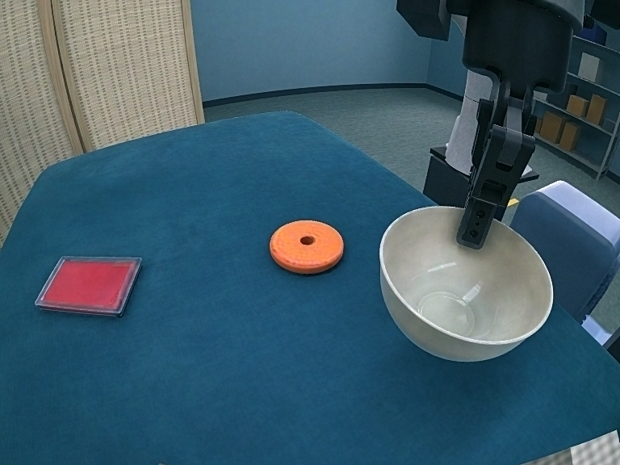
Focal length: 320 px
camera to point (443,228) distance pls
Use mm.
231 mm

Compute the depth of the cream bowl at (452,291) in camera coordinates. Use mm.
230 mm

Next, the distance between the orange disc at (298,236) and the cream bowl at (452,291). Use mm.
202 mm

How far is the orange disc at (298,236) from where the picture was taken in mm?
383 mm

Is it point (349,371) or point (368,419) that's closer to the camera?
Point (368,419)

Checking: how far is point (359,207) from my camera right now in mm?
462 mm

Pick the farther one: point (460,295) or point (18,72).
Point (18,72)

